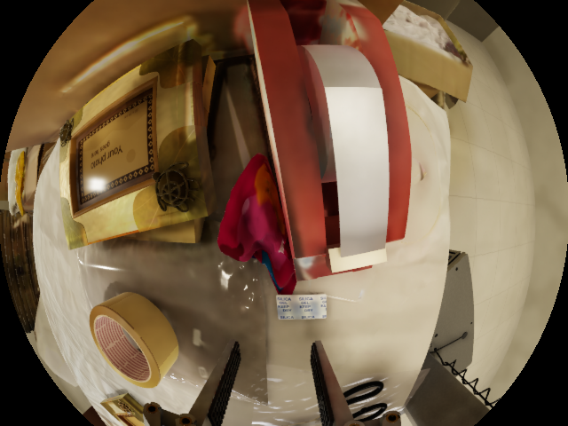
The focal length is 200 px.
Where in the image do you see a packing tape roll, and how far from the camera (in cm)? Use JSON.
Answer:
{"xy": [123, 354], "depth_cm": 12.8}

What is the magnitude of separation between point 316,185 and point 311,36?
0.113 m

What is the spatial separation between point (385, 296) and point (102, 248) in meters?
0.322

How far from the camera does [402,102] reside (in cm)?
7.1

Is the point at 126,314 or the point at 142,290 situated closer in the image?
the point at 126,314

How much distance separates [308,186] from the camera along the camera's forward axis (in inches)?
3.29

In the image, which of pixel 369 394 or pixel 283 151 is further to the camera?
pixel 369 394

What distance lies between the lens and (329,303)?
0.167 m

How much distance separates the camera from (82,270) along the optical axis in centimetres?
15.3

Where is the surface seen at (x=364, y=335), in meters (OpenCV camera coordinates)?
(0.084, 0.128, 0.166)

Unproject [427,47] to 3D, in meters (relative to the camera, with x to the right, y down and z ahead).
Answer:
(0.409, -0.472, 0.308)

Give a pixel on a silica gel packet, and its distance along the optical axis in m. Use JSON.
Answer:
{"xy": [292, 308], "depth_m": 0.163}

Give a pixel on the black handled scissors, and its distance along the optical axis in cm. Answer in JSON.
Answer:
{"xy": [356, 390], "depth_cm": 15.3}

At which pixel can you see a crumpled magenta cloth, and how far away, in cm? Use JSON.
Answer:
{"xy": [251, 223], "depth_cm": 13.9}

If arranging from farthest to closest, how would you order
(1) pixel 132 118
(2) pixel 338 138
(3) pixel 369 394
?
(3) pixel 369 394
(1) pixel 132 118
(2) pixel 338 138

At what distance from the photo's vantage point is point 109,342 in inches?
4.78

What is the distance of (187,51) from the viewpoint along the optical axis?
11.8 cm

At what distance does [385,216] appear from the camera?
0.276 feet

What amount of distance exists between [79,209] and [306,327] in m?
0.284

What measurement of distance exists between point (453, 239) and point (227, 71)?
1.027m

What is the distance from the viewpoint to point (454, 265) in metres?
0.368
